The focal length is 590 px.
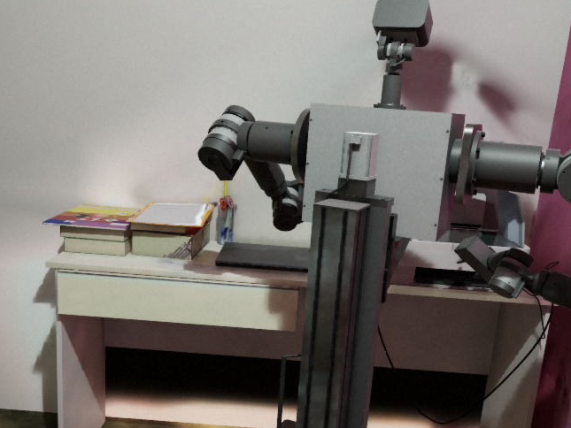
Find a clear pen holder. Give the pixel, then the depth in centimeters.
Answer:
[227, 230], 200.3 centimeters

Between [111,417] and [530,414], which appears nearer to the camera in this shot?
[530,414]

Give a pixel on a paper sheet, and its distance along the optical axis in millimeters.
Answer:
(167, 210), 1919 millimeters

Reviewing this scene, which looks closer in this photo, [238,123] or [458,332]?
[238,123]

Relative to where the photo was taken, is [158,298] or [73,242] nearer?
[158,298]

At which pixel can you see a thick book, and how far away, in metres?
(124, 247), 1.791 metres

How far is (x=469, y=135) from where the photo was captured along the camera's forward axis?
3.599ft

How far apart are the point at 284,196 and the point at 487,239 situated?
64.3cm

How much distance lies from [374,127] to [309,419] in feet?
1.885

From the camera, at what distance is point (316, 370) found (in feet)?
3.487

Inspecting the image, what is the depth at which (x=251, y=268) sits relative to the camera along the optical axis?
5.735 ft

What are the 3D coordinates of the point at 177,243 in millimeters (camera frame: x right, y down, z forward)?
(-329, 91, 1795)

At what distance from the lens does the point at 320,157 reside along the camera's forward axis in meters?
1.216

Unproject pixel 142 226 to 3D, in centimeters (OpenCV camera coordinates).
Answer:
(-43.2, 3.9, 177.8)

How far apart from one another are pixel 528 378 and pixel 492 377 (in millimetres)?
321

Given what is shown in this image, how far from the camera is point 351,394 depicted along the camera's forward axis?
1.127m

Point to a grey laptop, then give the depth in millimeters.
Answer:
(293,256), 1846 millimeters

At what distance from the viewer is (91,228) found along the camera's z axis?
1788 millimetres

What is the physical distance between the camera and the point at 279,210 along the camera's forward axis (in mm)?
1545

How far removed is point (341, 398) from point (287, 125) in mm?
598

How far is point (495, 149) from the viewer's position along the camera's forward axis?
112.2 centimetres
